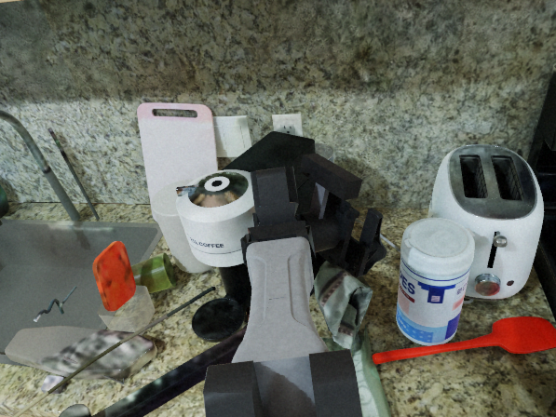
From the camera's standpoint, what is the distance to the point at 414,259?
61.9 centimetres

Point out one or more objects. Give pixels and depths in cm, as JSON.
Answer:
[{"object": "white container", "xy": [426, 292], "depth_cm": 64.2}, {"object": "red spatula", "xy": [508, 339], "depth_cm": 70.1}, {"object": "cutting board", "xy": [169, 160], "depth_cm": 102.6}, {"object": "plastic container", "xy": [121, 313], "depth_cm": 87.1}]

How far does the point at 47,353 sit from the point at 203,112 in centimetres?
59.0

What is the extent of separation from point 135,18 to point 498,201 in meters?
0.80

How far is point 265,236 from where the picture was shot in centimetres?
44.1

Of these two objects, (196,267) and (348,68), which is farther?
(196,267)

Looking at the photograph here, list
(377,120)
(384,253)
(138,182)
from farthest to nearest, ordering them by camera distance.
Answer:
(138,182) → (377,120) → (384,253)

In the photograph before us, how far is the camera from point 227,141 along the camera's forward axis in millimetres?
1004

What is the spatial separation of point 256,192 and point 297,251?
14.8 cm

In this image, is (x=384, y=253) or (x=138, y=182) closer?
(x=384, y=253)

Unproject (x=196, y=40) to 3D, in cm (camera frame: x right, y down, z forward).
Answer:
(-17.3, -35.5, 87.0)

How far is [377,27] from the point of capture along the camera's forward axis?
78.8 centimetres

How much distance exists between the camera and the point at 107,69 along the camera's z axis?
95.2cm

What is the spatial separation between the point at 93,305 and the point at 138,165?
1.333ft

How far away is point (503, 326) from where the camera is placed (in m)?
0.72

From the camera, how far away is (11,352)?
78.8cm

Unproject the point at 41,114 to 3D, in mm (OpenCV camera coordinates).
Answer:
(-612, -245, 1067)

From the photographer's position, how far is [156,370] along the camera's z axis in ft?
2.47
